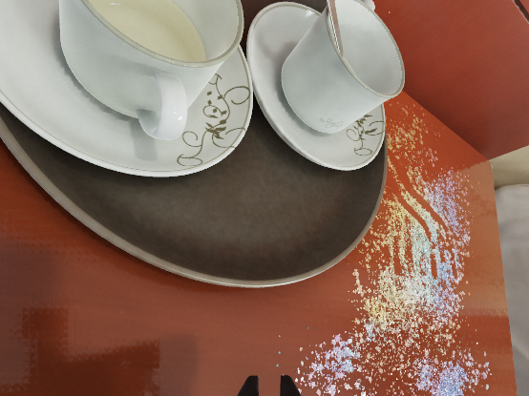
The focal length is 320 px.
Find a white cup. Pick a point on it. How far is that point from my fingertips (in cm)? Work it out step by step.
Where the fingertips would meet: at (269, 390), depth ≈ 10.4 cm
White cup: at (326, 73), depth ≈ 19.7 cm
Forward = object depth - fingertip depth = 19.7 - 10.4 = 9.3 cm
Right of the fingertips ≈ 3.3 cm
Down from the fingertips ≈ -15.0 cm
Total distance = sqrt(forward^2 + right^2 + down^2) = sqrt(9.3^2 + 3.3^2 + (-15.0)^2) = 18.0 cm
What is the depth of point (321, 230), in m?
0.237
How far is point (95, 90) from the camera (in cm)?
14.8
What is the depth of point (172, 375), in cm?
16.4
